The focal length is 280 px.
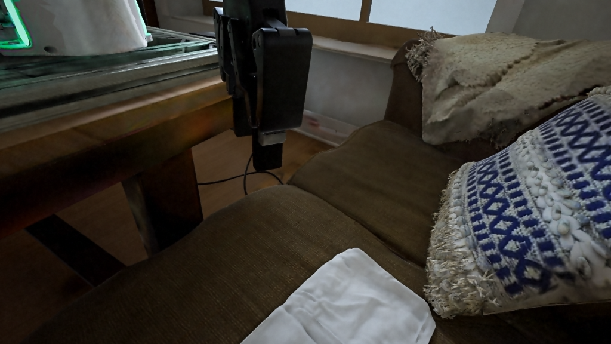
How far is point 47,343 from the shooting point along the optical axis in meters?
0.35

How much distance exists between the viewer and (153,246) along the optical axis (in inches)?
19.97

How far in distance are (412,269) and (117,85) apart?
547mm

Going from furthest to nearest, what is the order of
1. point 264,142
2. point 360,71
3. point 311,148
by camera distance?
1. point 311,148
2. point 360,71
3. point 264,142

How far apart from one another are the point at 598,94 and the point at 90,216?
163.4cm

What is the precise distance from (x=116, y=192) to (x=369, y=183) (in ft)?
4.07

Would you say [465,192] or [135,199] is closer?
[135,199]

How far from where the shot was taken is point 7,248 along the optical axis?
1032mm

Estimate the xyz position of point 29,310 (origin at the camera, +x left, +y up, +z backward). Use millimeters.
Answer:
(837, -421, -851)

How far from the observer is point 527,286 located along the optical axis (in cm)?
35.6

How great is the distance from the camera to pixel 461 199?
0.53 m

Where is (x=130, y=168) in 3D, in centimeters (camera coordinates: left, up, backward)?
(24.5, 0.5, -39.3)

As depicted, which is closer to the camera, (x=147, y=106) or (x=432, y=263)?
(x=147, y=106)

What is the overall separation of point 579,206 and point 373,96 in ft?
4.30

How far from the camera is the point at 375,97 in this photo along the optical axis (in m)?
1.57

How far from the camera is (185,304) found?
38.8 cm

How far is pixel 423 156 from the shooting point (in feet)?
2.69
